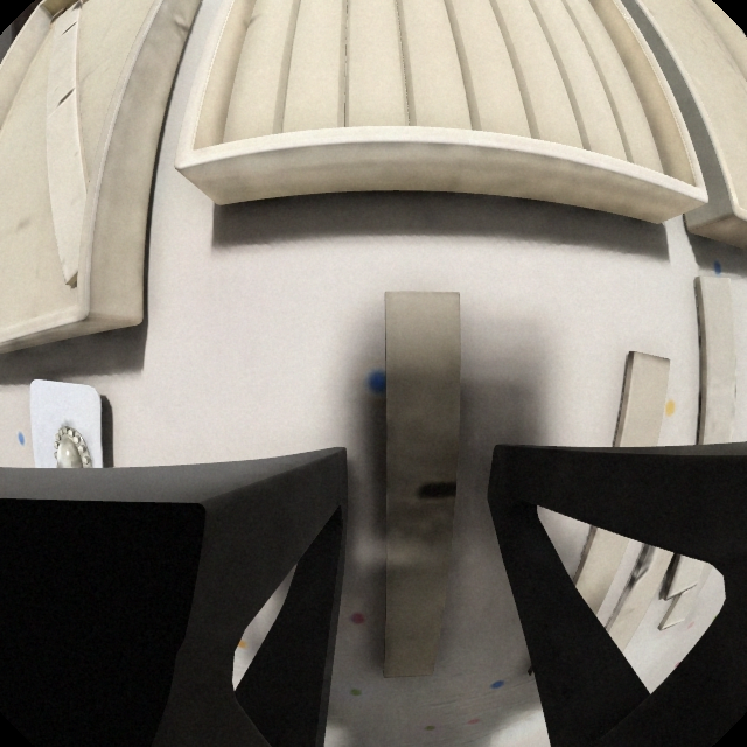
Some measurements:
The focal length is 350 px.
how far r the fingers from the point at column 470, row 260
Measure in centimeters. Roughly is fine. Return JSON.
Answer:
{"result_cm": 5}
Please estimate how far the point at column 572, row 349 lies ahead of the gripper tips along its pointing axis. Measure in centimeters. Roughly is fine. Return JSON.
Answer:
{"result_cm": 1}
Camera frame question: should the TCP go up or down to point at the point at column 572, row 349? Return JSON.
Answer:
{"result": "up"}
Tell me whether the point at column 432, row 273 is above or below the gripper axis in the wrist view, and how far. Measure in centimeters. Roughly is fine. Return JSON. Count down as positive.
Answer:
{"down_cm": -4}
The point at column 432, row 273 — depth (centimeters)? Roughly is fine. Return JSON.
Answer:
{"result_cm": 8}
